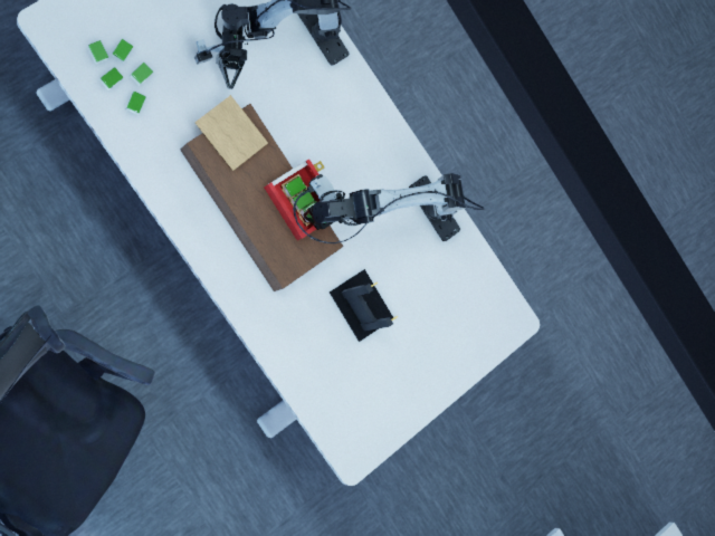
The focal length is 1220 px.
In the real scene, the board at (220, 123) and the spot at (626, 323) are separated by 208cm, point to point.
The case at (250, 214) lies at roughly 337cm from the camera.
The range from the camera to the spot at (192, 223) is 340cm.
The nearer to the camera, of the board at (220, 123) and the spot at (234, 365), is the board at (220, 123).
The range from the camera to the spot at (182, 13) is 345cm.
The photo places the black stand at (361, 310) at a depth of 348cm.
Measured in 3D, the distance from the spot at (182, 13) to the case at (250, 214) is 61cm.
